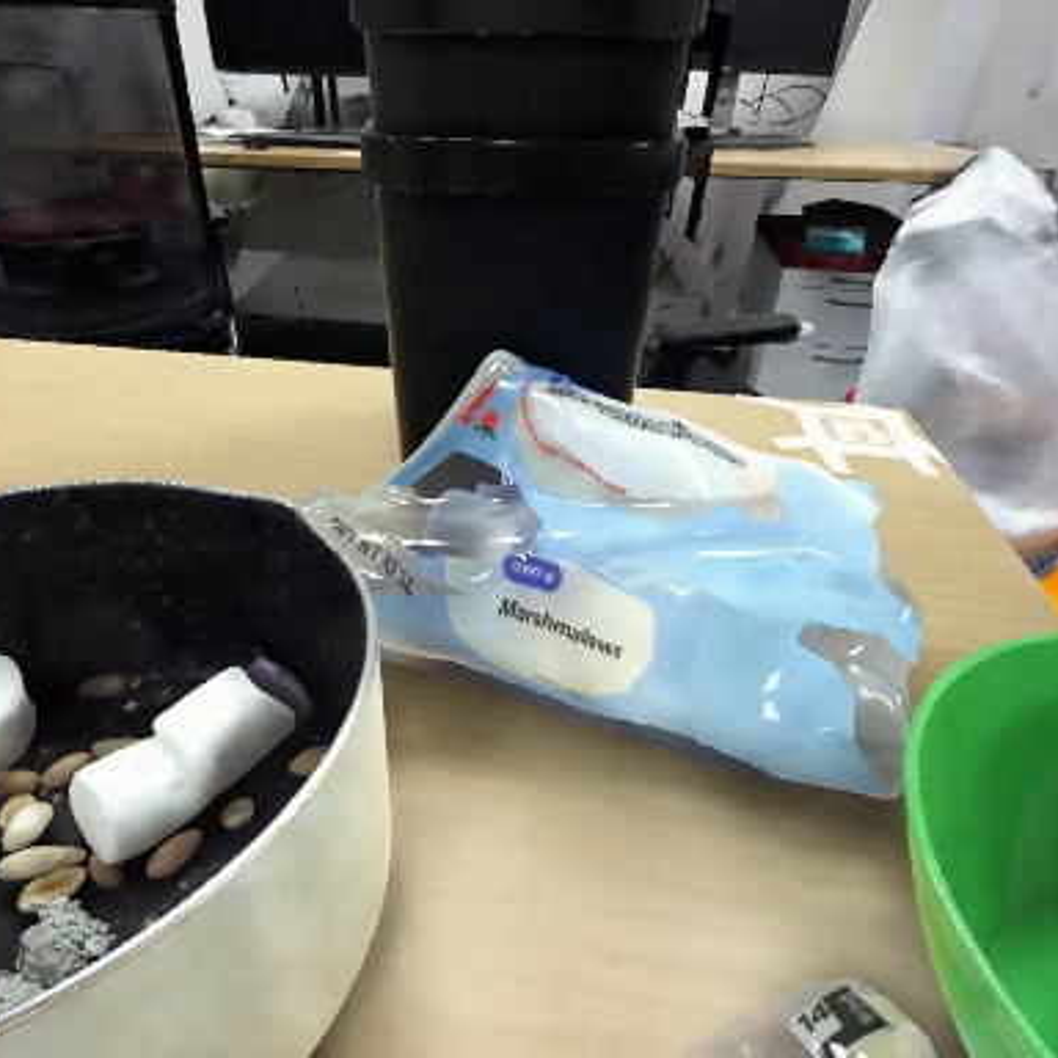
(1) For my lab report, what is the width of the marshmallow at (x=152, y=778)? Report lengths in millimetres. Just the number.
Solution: 31
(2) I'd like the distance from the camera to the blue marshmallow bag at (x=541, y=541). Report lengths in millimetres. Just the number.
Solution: 228
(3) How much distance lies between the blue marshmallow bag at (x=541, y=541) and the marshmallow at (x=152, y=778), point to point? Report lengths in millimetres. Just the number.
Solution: 125
